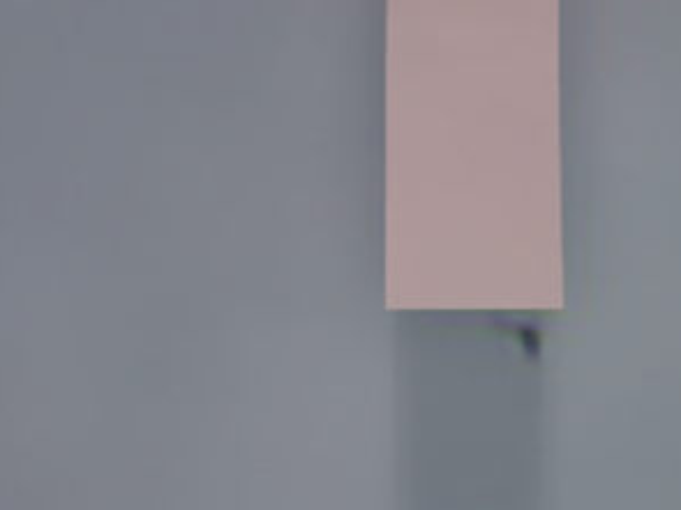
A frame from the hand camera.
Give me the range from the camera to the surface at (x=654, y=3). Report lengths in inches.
5.6 inches
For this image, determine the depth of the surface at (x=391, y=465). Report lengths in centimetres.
16.1 centimetres
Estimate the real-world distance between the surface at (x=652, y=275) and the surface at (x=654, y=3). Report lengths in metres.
0.034 metres
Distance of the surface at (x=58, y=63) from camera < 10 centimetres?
no
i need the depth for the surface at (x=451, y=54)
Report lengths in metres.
0.136 metres
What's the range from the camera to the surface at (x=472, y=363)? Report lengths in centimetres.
15.6 centimetres
